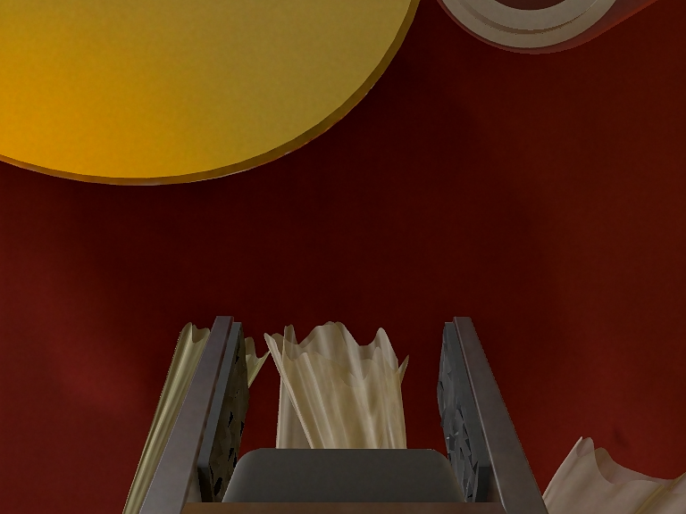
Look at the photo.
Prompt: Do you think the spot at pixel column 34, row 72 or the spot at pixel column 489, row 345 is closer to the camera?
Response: Measured from the camera, the closer of the spot at pixel column 34, row 72 and the spot at pixel column 489, row 345 is the spot at pixel column 34, row 72.

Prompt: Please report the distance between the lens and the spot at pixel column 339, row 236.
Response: From the viewpoint of this photo, the spot at pixel column 339, row 236 is 0.198 m away.

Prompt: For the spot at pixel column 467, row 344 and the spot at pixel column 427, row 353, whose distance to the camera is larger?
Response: Of the spot at pixel column 467, row 344 and the spot at pixel column 427, row 353, the one sitting further away is the spot at pixel column 427, row 353.

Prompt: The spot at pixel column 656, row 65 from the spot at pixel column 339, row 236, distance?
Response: The spot at pixel column 656, row 65 and the spot at pixel column 339, row 236 are 0.108 m apart.

